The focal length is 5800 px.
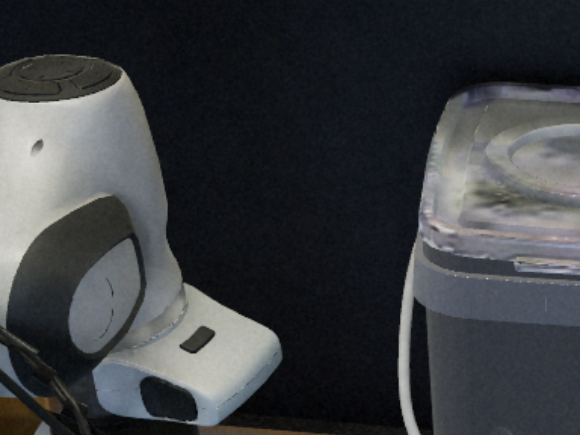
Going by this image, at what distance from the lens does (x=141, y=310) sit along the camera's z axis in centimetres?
288.1

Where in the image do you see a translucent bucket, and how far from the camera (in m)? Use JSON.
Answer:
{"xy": [539, 431], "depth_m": 3.379}

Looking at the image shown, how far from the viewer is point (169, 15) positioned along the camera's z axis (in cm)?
358.0

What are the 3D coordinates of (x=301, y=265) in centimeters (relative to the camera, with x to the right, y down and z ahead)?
(0.7, 3.0, 363.2)

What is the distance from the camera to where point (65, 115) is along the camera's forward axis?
9.254 ft

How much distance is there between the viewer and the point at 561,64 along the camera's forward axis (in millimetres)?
3551

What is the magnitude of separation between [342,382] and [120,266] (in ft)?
2.79

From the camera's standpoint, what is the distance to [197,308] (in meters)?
2.91

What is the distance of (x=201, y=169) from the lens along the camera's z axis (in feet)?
11.87

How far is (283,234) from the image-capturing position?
3625 mm

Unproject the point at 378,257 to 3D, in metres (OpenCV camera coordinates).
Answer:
(0.055, 0.025, 3.621)

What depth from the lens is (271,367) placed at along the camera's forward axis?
2901mm

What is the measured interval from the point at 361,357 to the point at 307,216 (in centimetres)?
10.0

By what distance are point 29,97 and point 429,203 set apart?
0.58 m
